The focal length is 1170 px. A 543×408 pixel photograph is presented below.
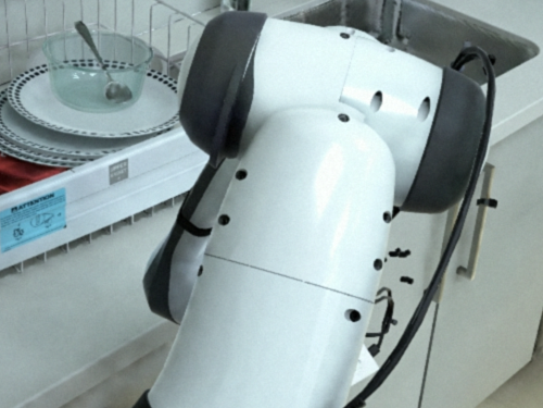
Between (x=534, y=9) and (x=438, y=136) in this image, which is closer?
(x=438, y=136)

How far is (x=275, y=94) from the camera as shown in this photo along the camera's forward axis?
29.66 inches

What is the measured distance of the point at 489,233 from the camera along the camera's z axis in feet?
7.044

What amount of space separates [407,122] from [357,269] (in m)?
0.126

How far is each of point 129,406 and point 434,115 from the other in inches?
33.53

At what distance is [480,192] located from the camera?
2.045m

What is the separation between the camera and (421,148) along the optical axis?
0.767 m

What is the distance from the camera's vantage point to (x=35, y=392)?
131.8cm

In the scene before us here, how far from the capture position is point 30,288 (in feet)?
4.830

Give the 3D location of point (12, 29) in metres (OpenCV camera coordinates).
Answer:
(-0.416, -0.279, 1.878)

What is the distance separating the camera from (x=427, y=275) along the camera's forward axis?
203.1cm

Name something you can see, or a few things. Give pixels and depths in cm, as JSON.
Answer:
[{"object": "glass bowl", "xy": [78, 91], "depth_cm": 163.9}]

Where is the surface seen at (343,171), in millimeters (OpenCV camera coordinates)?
(42, -19, 683)

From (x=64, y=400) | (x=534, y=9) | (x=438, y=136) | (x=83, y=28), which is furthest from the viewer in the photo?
(x=534, y=9)

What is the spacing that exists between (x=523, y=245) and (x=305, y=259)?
5.562 ft

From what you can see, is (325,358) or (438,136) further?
(438,136)

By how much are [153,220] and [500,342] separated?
1.057m

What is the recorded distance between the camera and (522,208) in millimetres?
2216
